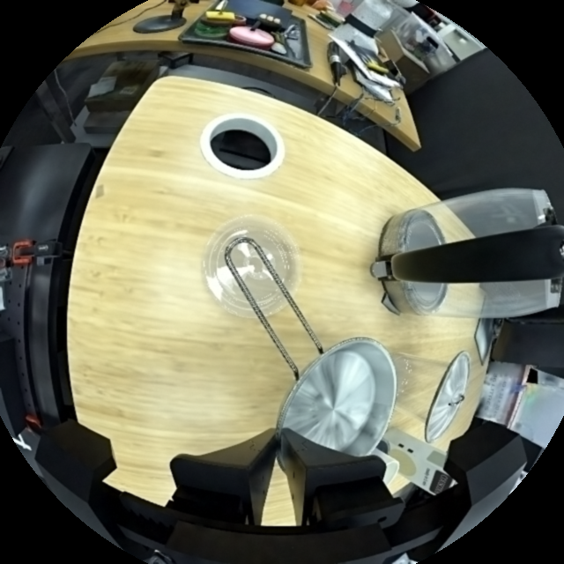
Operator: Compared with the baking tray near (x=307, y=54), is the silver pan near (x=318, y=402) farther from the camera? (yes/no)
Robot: No.
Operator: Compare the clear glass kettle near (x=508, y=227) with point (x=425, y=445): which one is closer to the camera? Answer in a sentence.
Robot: Out of the clear glass kettle near (x=508, y=227) and point (x=425, y=445), closest to the camera is the clear glass kettle near (x=508, y=227).
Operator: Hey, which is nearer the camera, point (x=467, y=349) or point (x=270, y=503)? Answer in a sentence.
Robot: In the depth comparison of point (x=467, y=349) and point (x=270, y=503), the closer one is point (x=270, y=503).
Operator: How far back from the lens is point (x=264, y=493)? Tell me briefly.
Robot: Point (x=264, y=493) sits 6.5 cm from the camera.
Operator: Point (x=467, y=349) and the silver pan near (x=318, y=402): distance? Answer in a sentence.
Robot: The vector from point (x=467, y=349) to the silver pan near (x=318, y=402) has a length of 57.2 cm.
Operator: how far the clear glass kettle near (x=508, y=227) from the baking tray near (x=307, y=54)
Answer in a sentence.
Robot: The distance from the clear glass kettle near (x=508, y=227) to the baking tray near (x=307, y=54) is 60.0 cm.
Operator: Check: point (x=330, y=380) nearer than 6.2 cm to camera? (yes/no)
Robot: No.
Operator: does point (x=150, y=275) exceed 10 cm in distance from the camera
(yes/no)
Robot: Yes.
